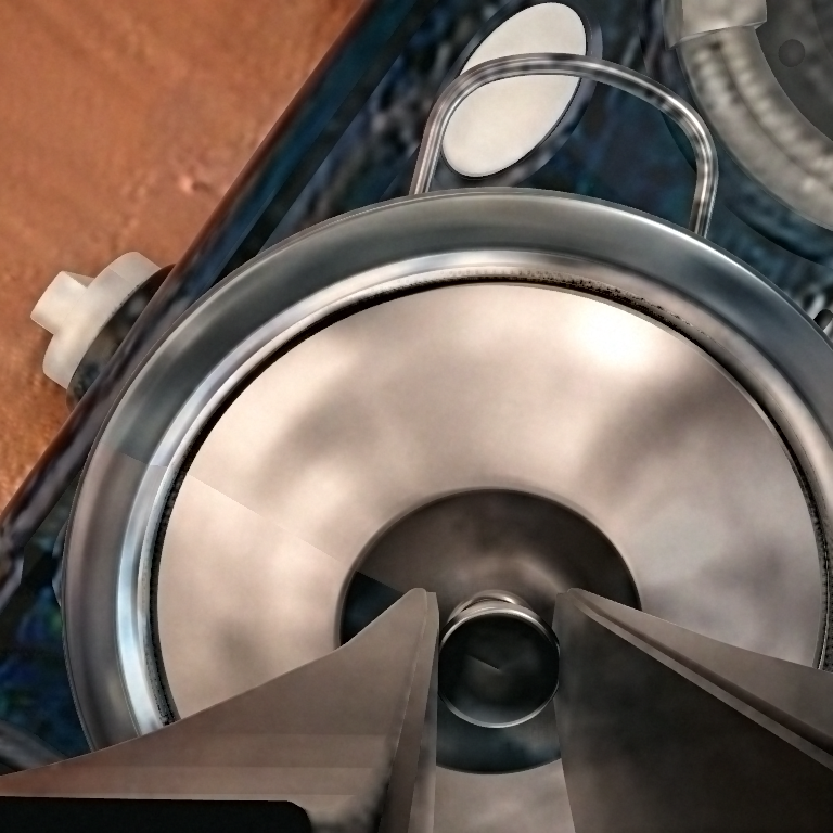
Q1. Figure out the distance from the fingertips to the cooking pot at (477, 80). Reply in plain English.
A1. It measures 0.062 m.

